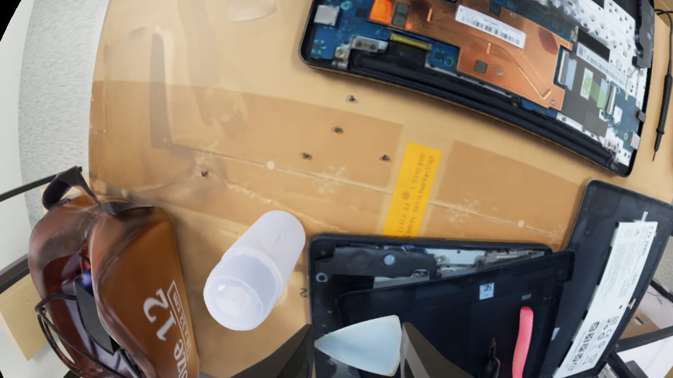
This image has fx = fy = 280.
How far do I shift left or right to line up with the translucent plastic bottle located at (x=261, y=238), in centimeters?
left 5.7
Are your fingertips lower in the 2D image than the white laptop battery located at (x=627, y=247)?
yes
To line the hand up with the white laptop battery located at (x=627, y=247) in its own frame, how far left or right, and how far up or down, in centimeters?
right 27.8, then down 2.6
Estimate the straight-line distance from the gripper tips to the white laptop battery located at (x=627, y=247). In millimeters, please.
297
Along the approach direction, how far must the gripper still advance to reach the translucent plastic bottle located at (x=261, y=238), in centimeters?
5.5
